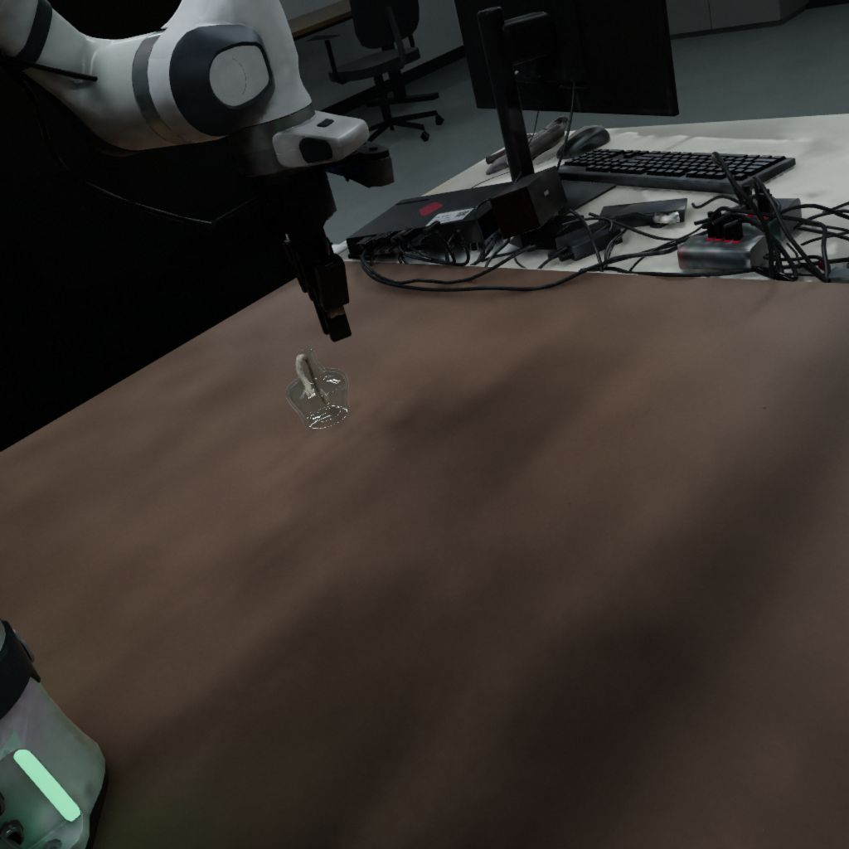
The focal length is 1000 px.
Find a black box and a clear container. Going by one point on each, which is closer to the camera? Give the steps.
Black box: at (573, 242), depth ≈ 150.8 cm
Clear container: at (317, 399), depth ≈ 117.6 cm
Depths: 117.6 < 150.8
Closer to the camera: clear container
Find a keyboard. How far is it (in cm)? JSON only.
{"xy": [623, 171], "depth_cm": 176.7}
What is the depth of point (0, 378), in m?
1.43
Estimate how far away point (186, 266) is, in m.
1.66
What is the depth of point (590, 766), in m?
0.67
